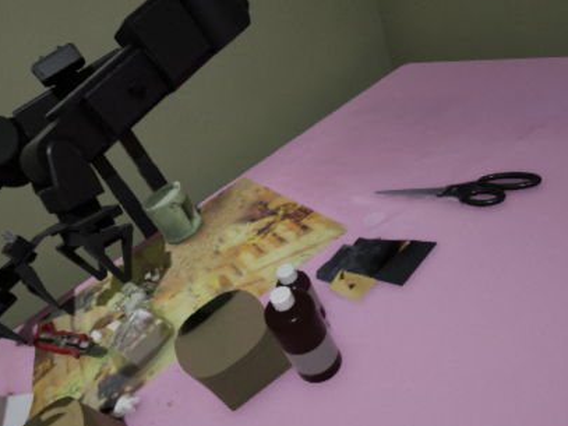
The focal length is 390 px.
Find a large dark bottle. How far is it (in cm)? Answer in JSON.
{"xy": [303, 338], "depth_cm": 32.4}
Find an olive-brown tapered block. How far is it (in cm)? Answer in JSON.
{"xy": [233, 341], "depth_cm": 35.9}
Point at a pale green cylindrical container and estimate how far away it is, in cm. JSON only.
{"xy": [177, 224], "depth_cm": 66.7}
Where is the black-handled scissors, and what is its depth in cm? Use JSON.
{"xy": [457, 194], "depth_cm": 45.1}
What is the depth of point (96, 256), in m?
0.489
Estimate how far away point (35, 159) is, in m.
0.464
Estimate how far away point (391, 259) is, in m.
0.429
